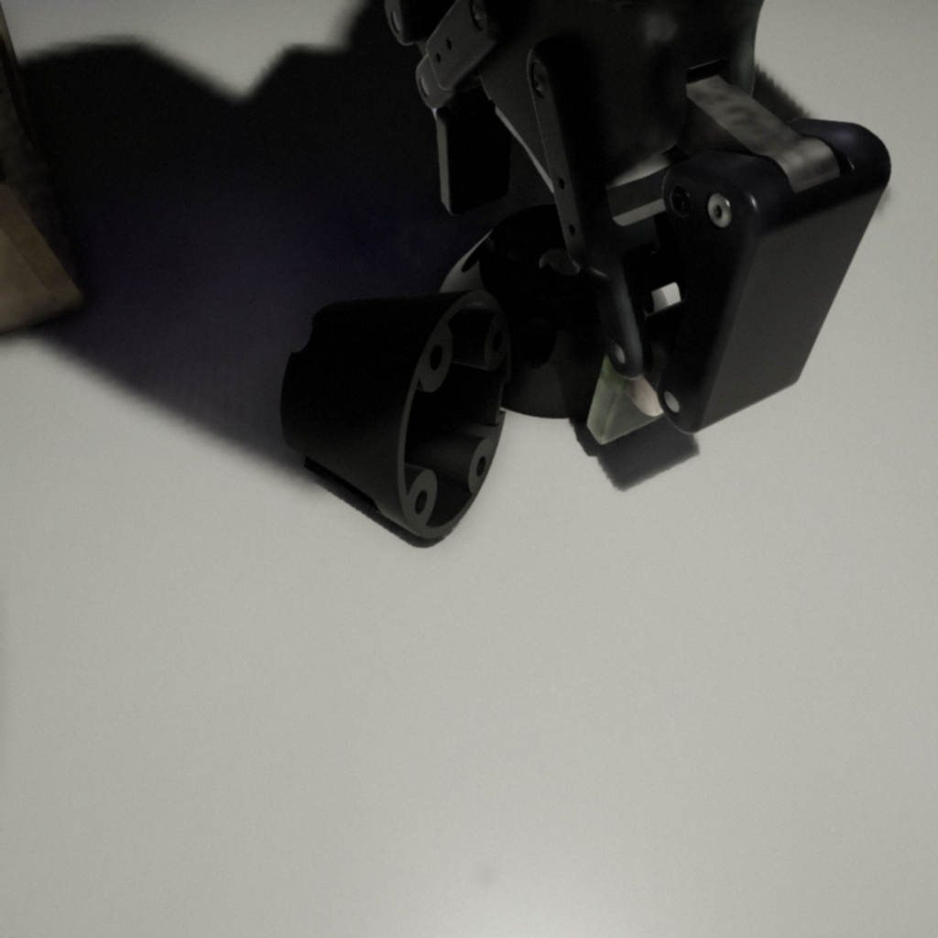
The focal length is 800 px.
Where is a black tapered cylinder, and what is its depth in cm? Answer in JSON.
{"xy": [409, 378], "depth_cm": 17.1}
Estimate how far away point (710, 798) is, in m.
0.188
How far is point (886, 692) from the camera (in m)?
0.199
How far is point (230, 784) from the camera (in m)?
0.190
